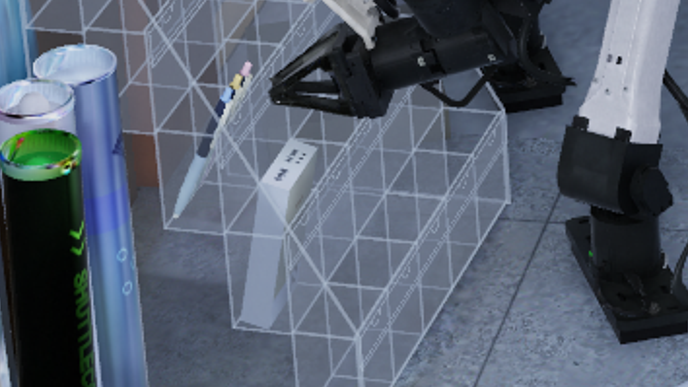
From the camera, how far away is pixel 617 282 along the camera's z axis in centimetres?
445.6

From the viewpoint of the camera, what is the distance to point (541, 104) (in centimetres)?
481.6

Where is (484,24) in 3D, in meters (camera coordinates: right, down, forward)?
(0.118, -0.141, 4.136)

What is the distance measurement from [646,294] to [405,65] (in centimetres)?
39.6

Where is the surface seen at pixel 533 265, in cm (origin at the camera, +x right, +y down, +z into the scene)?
(17.4, 6.6, 455.1)

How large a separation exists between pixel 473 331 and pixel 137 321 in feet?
1.24

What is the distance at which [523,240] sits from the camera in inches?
180.84

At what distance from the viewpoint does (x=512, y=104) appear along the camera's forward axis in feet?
15.78

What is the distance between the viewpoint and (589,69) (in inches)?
192.30

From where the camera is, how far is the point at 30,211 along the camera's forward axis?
3.97 m

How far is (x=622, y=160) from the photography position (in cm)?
437.8

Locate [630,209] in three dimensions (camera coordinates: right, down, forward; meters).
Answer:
(0.255, 0.014, 4.407)

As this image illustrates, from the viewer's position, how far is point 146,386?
4.25 metres

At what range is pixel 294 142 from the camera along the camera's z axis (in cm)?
428.1
